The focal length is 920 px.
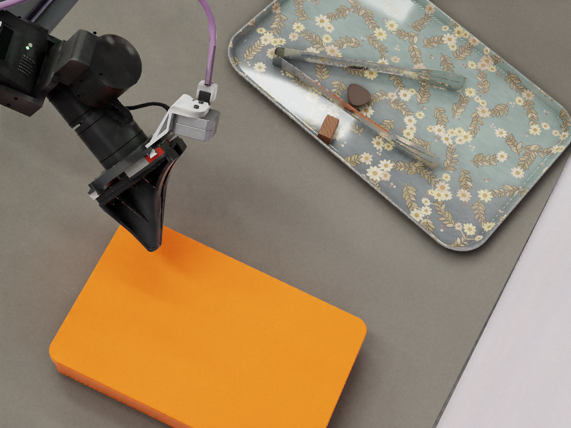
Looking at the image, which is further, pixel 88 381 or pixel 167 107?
pixel 88 381

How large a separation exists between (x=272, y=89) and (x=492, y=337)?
0.45 metres

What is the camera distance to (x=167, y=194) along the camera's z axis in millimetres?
1190

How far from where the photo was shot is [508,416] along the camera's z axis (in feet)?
2.72

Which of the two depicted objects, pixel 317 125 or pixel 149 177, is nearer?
pixel 149 177

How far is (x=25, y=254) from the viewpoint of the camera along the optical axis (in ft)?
3.72

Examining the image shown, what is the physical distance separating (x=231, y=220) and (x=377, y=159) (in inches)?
8.66

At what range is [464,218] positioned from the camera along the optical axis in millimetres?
1226

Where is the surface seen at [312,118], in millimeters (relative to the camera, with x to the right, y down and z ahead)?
(37, -130, 1255)

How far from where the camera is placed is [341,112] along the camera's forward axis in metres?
1.26

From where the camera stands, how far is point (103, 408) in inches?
42.27

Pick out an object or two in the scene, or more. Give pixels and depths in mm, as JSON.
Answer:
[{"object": "dark brown chocolate", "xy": [355, 91], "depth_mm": 1264}, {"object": "brown rectangular chocolate", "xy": [329, 126], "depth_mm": 1236}, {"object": "orange box lid", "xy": [233, 325], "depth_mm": 1066}]

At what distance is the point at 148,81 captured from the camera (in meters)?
1.25

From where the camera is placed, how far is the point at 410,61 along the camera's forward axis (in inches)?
51.63

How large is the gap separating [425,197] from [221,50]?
1.152 feet

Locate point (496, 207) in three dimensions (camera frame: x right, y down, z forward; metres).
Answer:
(0.285, -0.009, 1.239)

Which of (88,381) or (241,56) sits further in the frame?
(241,56)

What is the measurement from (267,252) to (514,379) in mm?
396
